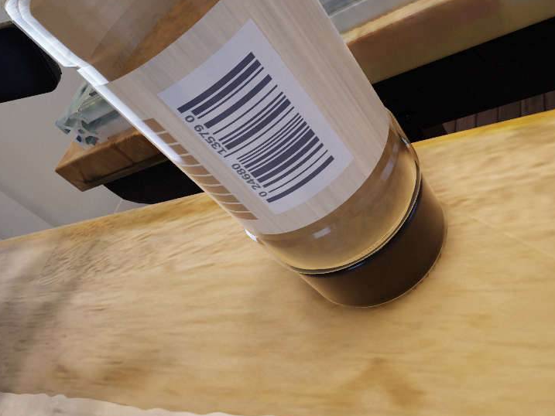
Range to the spot at <227, 143>? Answer: 8.8 centimeters
Check: the spot at <330, 288> nearer than 5.7 centimeters to camera? (Y/N) Answer: N
Is the spot at <516, 185> nearer to the camera than the spice bottle at <241, 117>, or the other way round? Answer: the spice bottle at <241, 117>
